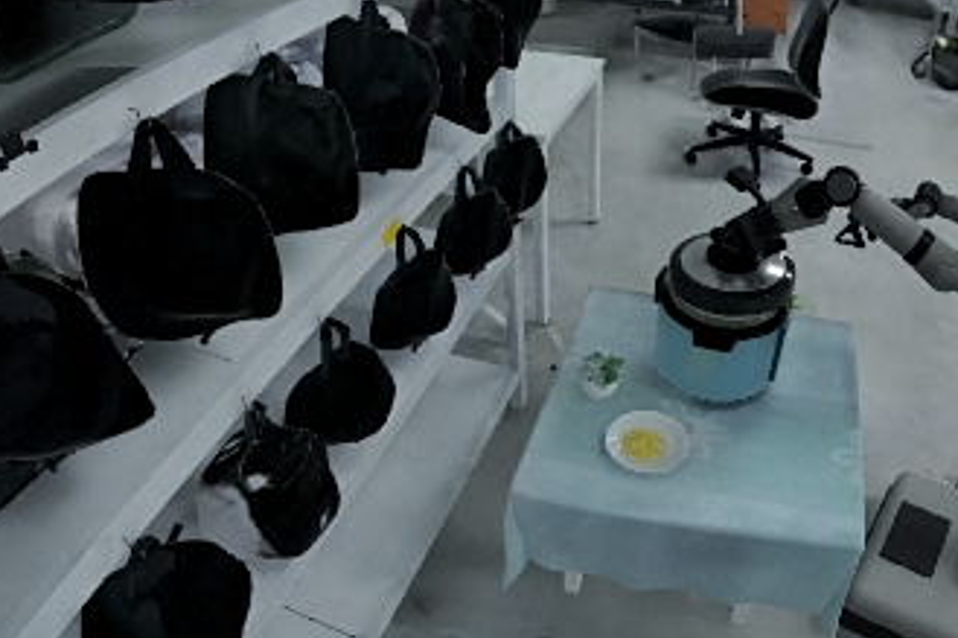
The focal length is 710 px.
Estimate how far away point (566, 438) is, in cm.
128.8
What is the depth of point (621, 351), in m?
1.488
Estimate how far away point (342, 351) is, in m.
1.069
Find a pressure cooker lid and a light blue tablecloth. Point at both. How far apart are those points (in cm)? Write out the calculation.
Pressure cooker lid: pixel (711, 281), depth: about 122.8 cm
Light blue tablecloth: pixel (697, 517), depth: about 112.7 cm
Offset in the image plane: about 39.7 cm
Depth offset = 122.8 - 112.7 = 10.1 cm
Distance = sqrt(offset in the image plane^2 + depth offset^2) = sqrt(39.7^2 + 10.1^2) = 41.0 cm
